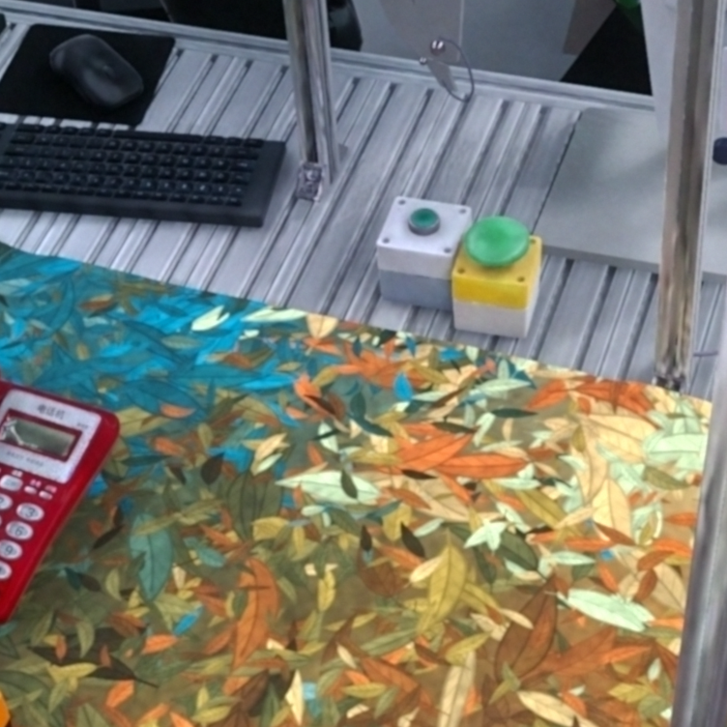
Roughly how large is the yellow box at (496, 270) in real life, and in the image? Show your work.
Actual size ~ 10.7 cm
Edge pixels: (488, 333), (504, 217)
Size in pixels = sqrt((504 - 488)**2 + (333 - 217)**2) = 117 px
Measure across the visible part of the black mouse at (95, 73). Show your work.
Actual size ~ 5.8 cm
Edge pixels: (78, 92), (115, 52)
Size in pixels = sqrt((115 - 78)**2 + (92 - 52)**2) = 54 px
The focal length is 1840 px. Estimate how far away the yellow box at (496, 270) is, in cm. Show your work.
Depth = focal length * actual size / size in pixels = 1840 * 10.7 / 117 = 168.3 cm
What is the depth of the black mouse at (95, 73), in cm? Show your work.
Depth = focal length * actual size / size in pixels = 1840 * 5.8 / 54 = 197.6 cm
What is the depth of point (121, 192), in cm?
179.7
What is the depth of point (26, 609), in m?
1.504
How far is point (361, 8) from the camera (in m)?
3.247
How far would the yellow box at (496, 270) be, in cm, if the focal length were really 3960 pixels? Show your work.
Depth = focal length * actual size / size in pixels = 3960 * 10.7 / 117 = 362.2 cm
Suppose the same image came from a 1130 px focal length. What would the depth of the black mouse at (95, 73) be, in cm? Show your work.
Depth = focal length * actual size / size in pixels = 1130 * 5.8 / 54 = 121.4 cm
